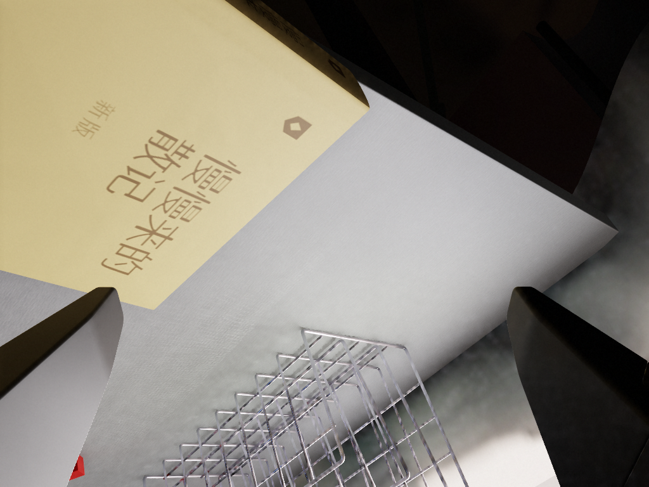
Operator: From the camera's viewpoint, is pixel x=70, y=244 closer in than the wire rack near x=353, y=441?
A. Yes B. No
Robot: A
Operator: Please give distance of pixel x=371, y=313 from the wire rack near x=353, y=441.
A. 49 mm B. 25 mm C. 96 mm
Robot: C
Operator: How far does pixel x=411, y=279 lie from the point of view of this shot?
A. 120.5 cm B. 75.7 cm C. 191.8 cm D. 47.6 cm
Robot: D
